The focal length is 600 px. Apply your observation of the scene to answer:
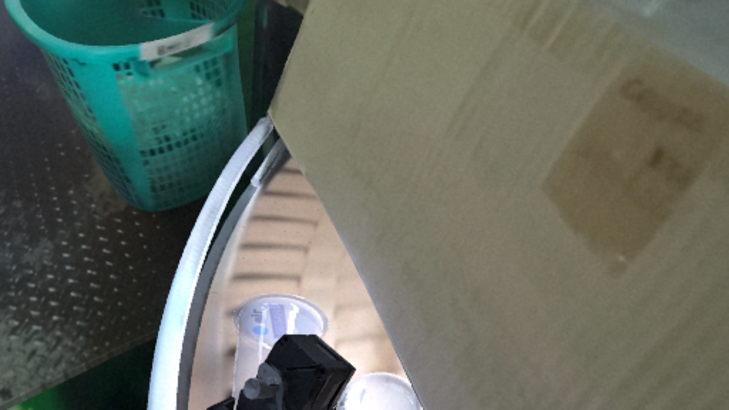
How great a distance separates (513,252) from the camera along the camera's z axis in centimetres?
23.6

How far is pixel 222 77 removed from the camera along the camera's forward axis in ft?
3.388

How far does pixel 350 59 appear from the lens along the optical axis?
37.8cm

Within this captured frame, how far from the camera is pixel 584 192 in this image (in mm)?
216

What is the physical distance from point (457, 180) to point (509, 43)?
65 millimetres

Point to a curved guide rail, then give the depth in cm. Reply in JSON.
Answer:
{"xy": [158, 396], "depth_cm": 39.2}

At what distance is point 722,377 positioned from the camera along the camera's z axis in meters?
0.171

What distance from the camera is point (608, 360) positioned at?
197 millimetres

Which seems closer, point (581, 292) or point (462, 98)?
point (581, 292)

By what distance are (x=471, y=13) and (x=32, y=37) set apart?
749mm

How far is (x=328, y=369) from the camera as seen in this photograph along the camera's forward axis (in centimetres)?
22.6

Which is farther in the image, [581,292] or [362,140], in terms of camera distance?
[362,140]

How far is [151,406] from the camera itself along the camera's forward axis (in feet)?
1.270

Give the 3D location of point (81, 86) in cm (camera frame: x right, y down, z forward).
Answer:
(-41.2, -17.3, 88.0)

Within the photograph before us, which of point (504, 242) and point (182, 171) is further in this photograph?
point (182, 171)

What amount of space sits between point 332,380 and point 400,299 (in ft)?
0.254

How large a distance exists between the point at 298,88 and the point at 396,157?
14.5 centimetres

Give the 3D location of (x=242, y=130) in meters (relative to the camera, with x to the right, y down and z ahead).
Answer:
(-0.267, -0.164, 1.327)
